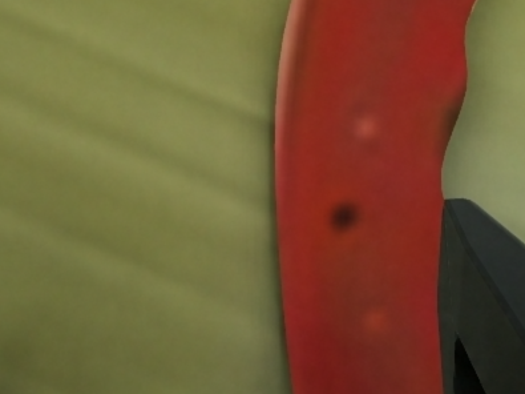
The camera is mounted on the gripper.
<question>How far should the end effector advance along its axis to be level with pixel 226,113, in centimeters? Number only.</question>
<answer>8</answer>
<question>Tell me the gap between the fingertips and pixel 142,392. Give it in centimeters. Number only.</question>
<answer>8</answer>
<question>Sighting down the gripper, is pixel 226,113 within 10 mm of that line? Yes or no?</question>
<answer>No.</answer>
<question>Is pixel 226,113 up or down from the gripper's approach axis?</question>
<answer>down</answer>
